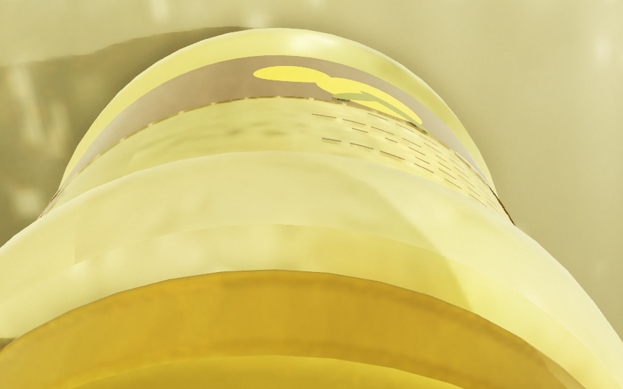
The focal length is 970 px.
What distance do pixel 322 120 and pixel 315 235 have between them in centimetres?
4.7

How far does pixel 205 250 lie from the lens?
98 mm

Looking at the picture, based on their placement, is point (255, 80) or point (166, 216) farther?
point (255, 80)

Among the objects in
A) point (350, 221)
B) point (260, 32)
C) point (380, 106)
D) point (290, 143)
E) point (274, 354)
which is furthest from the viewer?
point (260, 32)

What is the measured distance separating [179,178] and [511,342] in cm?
4.0

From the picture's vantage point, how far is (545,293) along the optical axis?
10.5cm

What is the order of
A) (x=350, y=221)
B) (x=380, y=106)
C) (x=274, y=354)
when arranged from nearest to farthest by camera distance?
(x=274, y=354) < (x=350, y=221) < (x=380, y=106)

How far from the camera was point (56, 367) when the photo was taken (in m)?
0.083

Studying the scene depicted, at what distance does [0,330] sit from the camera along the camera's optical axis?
0.100m

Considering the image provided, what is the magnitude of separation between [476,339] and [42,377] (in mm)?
39

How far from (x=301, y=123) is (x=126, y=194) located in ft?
0.135

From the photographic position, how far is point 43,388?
8.0 centimetres

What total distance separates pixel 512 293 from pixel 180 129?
0.062 meters

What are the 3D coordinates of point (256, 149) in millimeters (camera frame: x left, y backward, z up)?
(7, -127, 6)

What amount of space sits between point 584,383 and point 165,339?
0.048 m

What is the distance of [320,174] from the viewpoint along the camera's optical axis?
10.7 centimetres

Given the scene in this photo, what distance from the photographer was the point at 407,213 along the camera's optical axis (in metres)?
0.104

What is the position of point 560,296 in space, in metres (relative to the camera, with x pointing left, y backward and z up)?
(-0.028, -0.107, -0.011)

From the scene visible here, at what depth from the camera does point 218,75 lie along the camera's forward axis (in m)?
0.178

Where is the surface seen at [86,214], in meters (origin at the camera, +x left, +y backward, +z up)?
(0.025, -0.106, -0.002)

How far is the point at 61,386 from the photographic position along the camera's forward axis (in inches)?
3.14
